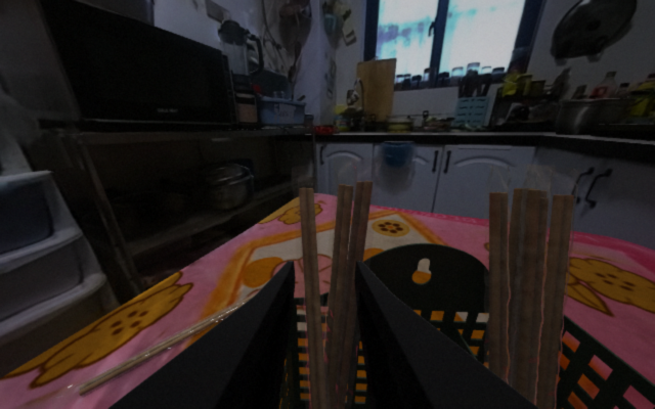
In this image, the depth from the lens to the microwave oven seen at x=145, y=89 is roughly 612 mm.
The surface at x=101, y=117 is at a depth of 542 mm.
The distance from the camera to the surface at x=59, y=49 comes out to 465 mm.
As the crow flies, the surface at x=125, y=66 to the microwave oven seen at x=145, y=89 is 61 mm.
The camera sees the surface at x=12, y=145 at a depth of 469 mm.
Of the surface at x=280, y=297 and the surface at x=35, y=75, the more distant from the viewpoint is the surface at x=35, y=75.
